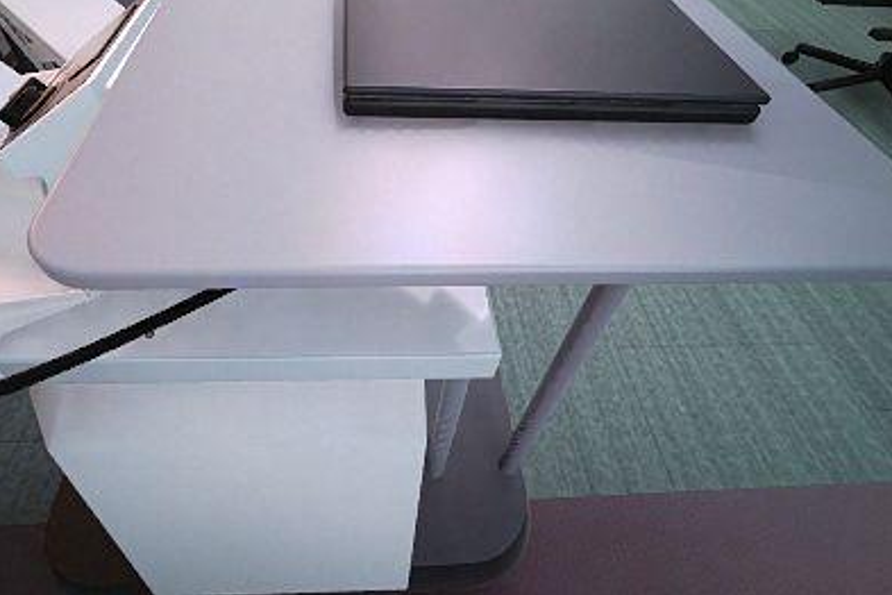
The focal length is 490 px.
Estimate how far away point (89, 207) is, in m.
0.204
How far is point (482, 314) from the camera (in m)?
0.348
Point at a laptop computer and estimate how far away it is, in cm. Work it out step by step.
Position in the image: (586, 3)
Opposite edges: (343, 8), (687, 15)
Size in the image = √((687 - 343)² + (15 - 8)²) = 344 px
Real size ≈ 22.8 cm
Distance from the camera = focal length × real size / size in the image = 490 × 22.8 / 344 = 32.5 cm
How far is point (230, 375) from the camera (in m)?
0.335
